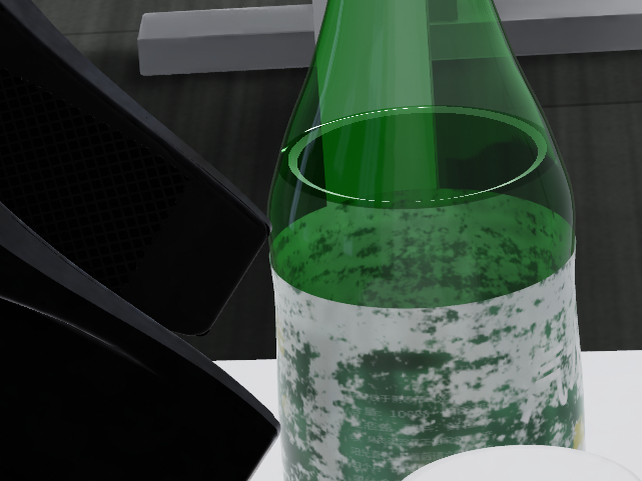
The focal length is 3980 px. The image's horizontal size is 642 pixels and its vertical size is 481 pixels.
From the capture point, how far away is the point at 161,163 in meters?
0.581

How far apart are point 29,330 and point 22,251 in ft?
0.042

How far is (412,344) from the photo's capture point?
76.9 centimetres

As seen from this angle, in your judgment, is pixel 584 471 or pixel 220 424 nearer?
pixel 220 424

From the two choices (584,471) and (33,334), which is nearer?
(33,334)

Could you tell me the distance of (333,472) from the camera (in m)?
0.786

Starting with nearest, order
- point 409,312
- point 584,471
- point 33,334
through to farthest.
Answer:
point 33,334
point 584,471
point 409,312

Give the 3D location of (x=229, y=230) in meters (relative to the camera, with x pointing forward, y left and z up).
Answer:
(0.585, 0.013, 0.001)

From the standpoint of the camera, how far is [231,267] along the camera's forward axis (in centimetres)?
58.7

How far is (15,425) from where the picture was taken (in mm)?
514

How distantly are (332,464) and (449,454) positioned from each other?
0.97 inches

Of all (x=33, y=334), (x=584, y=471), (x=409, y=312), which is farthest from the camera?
(x=409, y=312)

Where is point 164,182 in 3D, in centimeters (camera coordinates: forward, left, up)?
(58.2, 2.3, 0.8)

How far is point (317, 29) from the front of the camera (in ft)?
8.093

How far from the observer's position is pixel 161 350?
510 mm

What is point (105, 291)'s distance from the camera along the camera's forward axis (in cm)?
51.1

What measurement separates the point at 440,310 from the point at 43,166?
0.641ft

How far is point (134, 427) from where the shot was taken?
1.688ft

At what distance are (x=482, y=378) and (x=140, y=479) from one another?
10.29 inches

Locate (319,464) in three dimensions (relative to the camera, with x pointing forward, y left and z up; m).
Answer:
(0.788, 0.000, -0.044)

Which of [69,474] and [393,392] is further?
[393,392]
